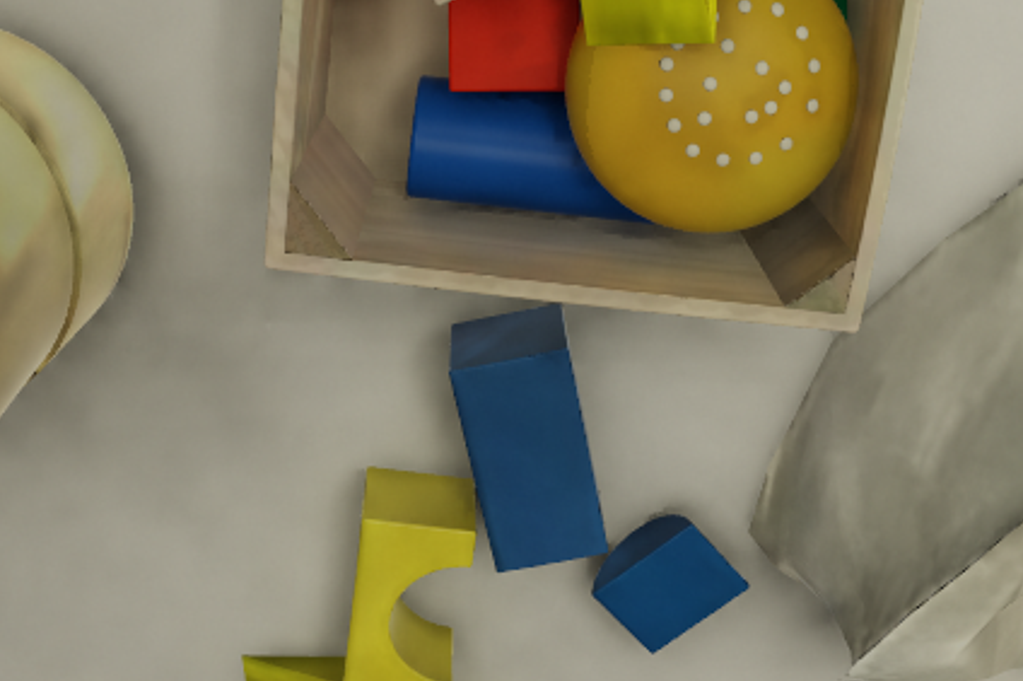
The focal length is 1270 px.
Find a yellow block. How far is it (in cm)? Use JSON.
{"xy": [423, 522], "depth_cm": 32.0}
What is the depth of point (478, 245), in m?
0.28
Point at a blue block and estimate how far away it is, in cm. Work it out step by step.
Position in the image: (515, 390)
Endpoints: (500, 314), (549, 562)
Size in pixels = √((549 - 500)² + (562 - 314)²) = 253 px
Physical size ≈ 6.6 cm
Depth = focal length · physical size / size in pixels = 1270 · 6.6 / 253 = 33.1 cm
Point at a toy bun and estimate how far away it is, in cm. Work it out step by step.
Position in the image: (696, 141)
Endpoints: (590, 168), (844, 21)
Size in pixels = √((844 - 590)² + (168 - 21)²) = 293 px
Physical size ≈ 6.4 cm
Depth = focal length · physical size / size in pixels = 1270 · 6.4 / 293 = 27.7 cm
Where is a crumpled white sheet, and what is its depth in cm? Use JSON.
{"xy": [1009, 315], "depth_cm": 29.5}
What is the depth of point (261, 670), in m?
0.36
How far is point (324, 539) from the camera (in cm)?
35.5
